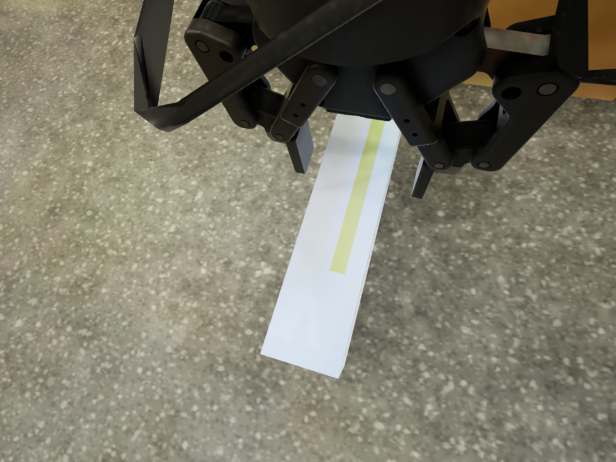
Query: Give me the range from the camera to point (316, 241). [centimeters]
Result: 18.1
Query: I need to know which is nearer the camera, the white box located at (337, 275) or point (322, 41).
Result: point (322, 41)
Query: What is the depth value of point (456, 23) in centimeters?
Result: 8.6
